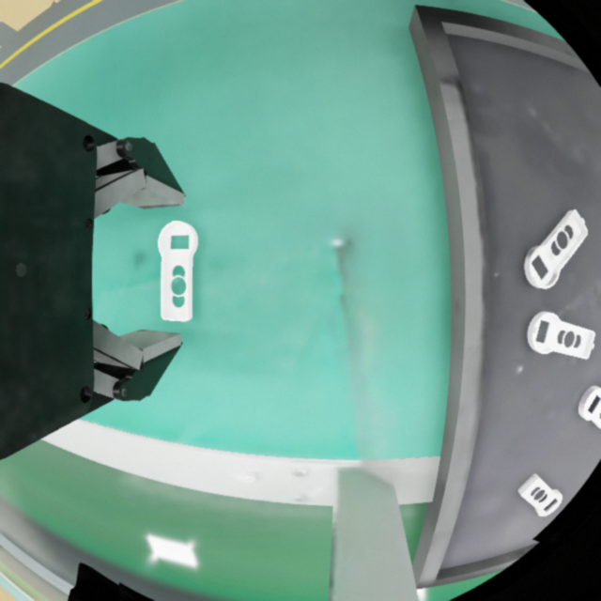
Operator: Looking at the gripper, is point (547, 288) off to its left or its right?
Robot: Right
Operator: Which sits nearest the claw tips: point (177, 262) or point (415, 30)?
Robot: Point (177, 262)
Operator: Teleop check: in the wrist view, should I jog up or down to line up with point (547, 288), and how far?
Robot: 9 mm down
